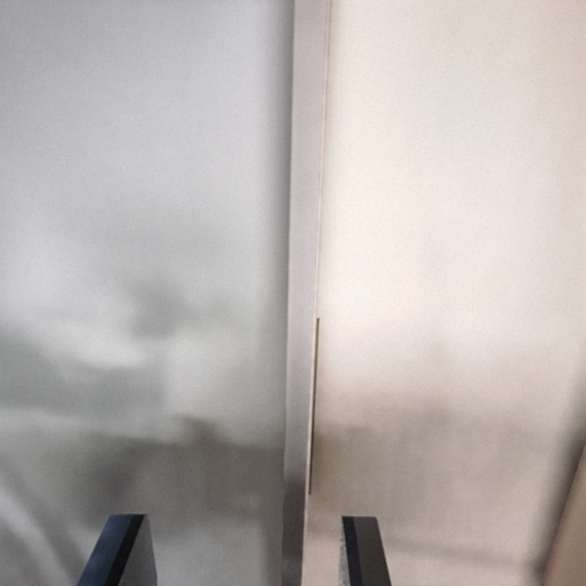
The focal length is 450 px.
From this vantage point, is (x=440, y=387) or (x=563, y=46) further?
(x=440, y=387)

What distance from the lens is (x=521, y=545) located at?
155 millimetres

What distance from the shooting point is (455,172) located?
11.1cm

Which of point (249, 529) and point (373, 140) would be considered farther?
point (249, 529)

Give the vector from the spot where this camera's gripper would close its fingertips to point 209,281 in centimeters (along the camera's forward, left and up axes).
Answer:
(2.7, 1.3, 5.7)

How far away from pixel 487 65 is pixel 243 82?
0.056 metres

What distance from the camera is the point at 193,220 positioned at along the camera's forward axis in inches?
4.68

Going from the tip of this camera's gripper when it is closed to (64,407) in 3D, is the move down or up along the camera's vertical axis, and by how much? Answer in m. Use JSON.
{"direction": "up", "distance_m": 0.018}

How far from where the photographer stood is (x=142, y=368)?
135mm

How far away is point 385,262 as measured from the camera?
0.393 feet

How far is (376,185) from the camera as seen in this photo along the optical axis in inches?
4.44

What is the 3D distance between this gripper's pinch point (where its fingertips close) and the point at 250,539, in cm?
6.9

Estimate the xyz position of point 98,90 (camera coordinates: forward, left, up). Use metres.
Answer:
(0.108, 0.046, 0.048)

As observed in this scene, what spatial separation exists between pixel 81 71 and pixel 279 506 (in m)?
0.140

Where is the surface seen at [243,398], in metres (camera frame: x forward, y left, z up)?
(0.138, 0.015, -0.032)

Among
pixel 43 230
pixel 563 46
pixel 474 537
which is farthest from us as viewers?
pixel 474 537

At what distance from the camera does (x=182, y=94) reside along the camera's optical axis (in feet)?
0.355

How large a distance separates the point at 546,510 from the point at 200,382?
4.72 inches

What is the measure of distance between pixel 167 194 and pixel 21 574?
0.156 meters

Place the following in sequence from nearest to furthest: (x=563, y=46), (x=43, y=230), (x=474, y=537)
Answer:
(x=563, y=46) → (x=43, y=230) → (x=474, y=537)

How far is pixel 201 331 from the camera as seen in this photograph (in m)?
0.130

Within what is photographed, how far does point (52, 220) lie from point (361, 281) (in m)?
0.083

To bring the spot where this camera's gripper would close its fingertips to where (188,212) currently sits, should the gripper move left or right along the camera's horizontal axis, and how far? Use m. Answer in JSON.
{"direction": "left", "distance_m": 0.018}

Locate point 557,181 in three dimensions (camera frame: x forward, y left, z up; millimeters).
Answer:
(111, -65, 27)

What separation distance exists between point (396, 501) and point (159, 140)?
0.430ft

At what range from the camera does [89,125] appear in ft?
0.365
